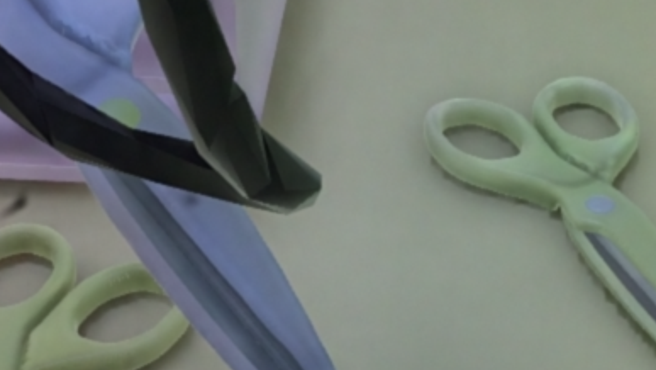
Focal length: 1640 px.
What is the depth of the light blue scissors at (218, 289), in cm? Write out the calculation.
Real span ~ 1.9 cm
Edge pixels: (184, 315), (271, 250)
Span in pixels = sqrt((271 - 184)**2 + (315 - 250)**2) = 109 px
Distance from the camera = focal length * real span / span in pixels = 1640 * 1.9 / 109 = 28.6 cm
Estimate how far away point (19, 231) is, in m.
0.429
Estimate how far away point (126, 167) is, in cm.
18.5
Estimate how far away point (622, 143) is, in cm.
46.5
